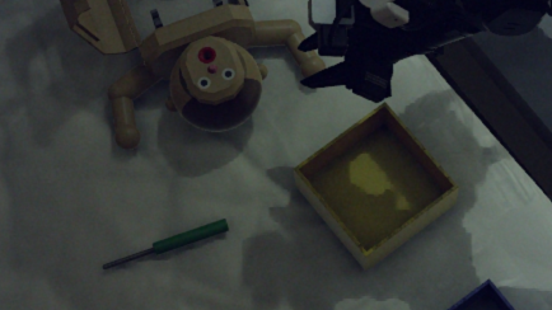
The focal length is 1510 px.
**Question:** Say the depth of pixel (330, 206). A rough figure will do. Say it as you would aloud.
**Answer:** One hundred sixty-eight centimetres

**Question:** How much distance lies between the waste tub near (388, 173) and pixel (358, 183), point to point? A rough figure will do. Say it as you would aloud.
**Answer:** Four centimetres

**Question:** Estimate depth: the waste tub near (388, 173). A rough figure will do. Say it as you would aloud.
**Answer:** One hundred sixty-nine centimetres

